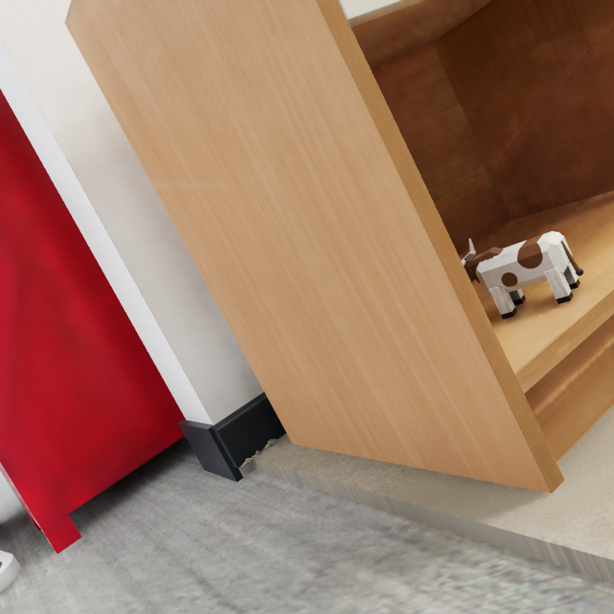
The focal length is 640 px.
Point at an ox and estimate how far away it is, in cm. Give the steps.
Position in the image: (539, 256)
Opposite edges: (477, 281), (572, 255)
Span in the image = √((572 - 477)² + (281 - 255)²) = 98 px
Actual span ≈ 6.5 cm
Distance from the camera = focal length · actual span / span in the image = 640 · 6.5 / 98 = 42.4 cm
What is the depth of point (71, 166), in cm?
60.6
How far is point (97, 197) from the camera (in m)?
0.615
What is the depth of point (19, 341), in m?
0.717
